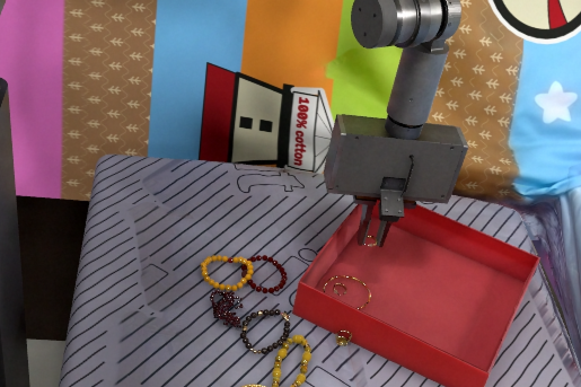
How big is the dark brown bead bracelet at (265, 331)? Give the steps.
Real size ≈ 5.4 cm
Edge pixels: (242, 331), (288, 331)
Size in pixels = 288 − 242 = 46 px
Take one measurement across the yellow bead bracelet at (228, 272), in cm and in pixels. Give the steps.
Real size ≈ 6.3 cm
Edge pixels: (202, 271), (252, 274)
Size in pixels = √((252 − 202)² + (274 − 271)²) = 50 px
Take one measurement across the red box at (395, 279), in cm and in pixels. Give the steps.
Real size ≈ 25.8 cm
Edge pixels: (322, 248), (508, 329)
Size in pixels = √((508 − 322)² + (329 − 248)²) = 203 px
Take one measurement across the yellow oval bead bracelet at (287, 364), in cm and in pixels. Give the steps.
Real size ≈ 3.7 cm
Edge pixels: (275, 361), (306, 369)
Size in pixels = √((306 − 275)² + (369 − 361)²) = 32 px
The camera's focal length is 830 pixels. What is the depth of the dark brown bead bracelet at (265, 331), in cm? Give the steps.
Distance = focal length × real size ÷ size in pixels = 830 × 5.4 ÷ 46 = 97.4 cm
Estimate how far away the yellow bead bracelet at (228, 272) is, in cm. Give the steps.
Distance = focal length × real size ÷ size in pixels = 830 × 6.3 ÷ 50 = 104.6 cm
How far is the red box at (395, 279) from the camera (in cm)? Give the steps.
Distance = focal length × real size ÷ size in pixels = 830 × 25.8 ÷ 203 = 105.5 cm
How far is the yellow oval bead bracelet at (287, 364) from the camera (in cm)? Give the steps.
Distance = focal length × real size ÷ size in pixels = 830 × 3.7 ÷ 32 = 96.0 cm
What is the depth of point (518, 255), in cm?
110.3
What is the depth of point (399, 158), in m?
0.96
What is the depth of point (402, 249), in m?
1.14
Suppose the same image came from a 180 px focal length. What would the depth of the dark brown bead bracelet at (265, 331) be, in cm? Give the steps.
Distance = focal length × real size ÷ size in pixels = 180 × 5.4 ÷ 46 = 21.1 cm
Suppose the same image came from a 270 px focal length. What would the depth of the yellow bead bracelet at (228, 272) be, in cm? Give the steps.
Distance = focal length × real size ÷ size in pixels = 270 × 6.3 ÷ 50 = 34.0 cm
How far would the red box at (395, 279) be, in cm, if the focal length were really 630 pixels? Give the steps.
Distance = focal length × real size ÷ size in pixels = 630 × 25.8 ÷ 203 = 80.1 cm
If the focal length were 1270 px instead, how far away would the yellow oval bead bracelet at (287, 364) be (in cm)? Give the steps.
Distance = focal length × real size ÷ size in pixels = 1270 × 3.7 ÷ 32 = 146.8 cm
